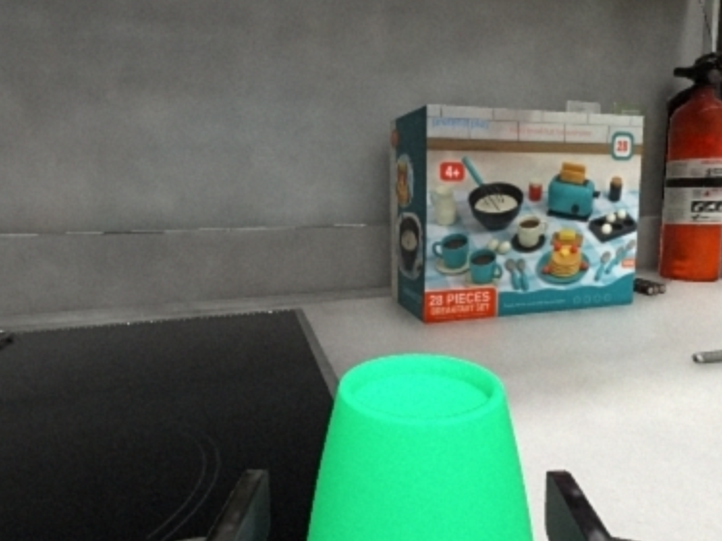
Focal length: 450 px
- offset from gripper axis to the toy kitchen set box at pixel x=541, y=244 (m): right by 0.168, up by 0.038
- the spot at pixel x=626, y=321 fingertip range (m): 0.435
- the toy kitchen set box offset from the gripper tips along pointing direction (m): 0.383
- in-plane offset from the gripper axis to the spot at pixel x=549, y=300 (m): right by 0.181, down by 0.030
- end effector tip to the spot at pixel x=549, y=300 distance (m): 0.431
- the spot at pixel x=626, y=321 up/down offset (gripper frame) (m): down by 0.045
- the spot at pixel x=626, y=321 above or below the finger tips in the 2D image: above
